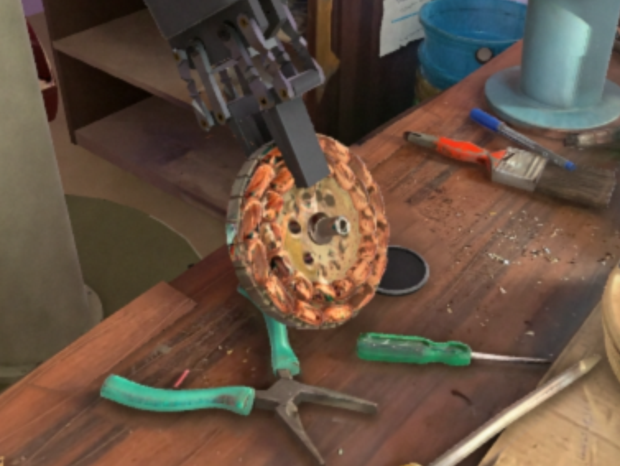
From where this photo was taken, how far away is pixel (0, 83), in cm? Number only. 81.0
Give an estimate of the distance between the teal handled long nose pliers located at (283, 407) and the motor core located at (321, 275). Report lengths in cm. Number only. 8.7
110 cm: is the motor core located at (321, 275) farther than that from the camera? no
Find the distance between pixel (0, 83) and the green screwdriver located at (393, 343). Report lengths in cm. Number only. 53.9
depth of the teal handled long nose pliers located at (283, 407)
Report lengths in cm. Number only. 47.0
Range to pixel (30, 384), in cm? Number only. 50.1
Report the point-to-point distance between pixel (30, 384) and pixel (553, 55). Report lengths in cm. Number only. 54.5
Report the depth value at the green screwdriver located at (393, 343). Report lengths in cm. Number only. 50.4
